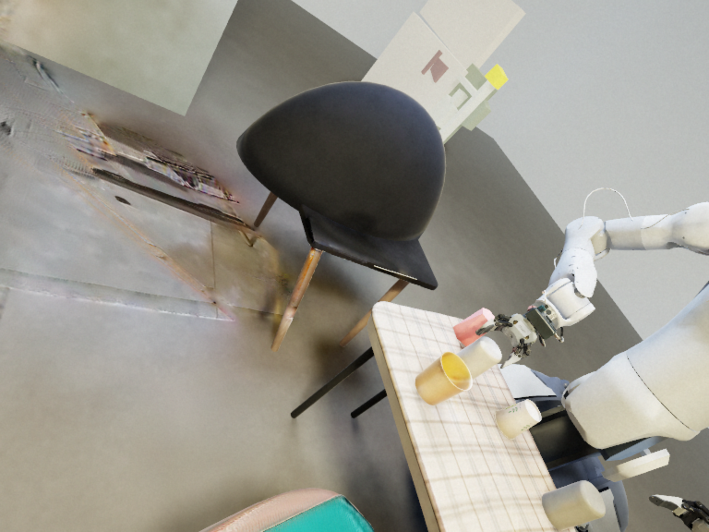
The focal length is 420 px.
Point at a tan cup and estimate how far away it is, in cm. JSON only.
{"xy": [435, 380], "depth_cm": 85.3}
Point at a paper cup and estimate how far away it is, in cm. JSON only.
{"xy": [511, 416], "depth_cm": 96.5}
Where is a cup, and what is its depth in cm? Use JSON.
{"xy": [573, 506], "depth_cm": 85.3}
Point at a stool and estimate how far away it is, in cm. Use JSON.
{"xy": [284, 501], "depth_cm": 63.1}
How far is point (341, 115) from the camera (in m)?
1.131
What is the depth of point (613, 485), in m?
1.375
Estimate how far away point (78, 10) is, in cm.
148.5
